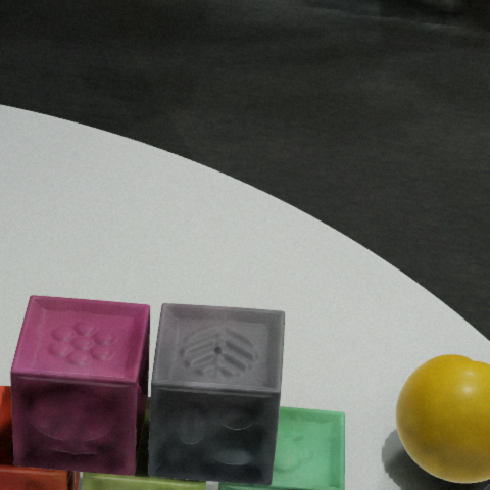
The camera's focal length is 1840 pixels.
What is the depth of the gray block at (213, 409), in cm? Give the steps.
True size ≈ 7.5 cm
Edge pixels: (209, 480), (221, 306)
Size in the image = √((221 - 209)² + (480 - 306)²) = 174 px
Distance from the camera = focal length × true size / size in the image = 1840 × 7.5 / 174 = 79.3 cm
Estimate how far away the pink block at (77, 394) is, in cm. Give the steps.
True size ≈ 7.4 cm
Edge pixels: (71, 470), (86, 299)
Size in the image = √((86 - 71)² + (470 - 299)²) = 172 px
Distance from the camera = focal length × true size / size in the image = 1840 × 7.4 / 172 = 79.2 cm
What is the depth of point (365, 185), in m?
2.390
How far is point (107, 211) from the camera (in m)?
1.040
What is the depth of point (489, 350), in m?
0.949
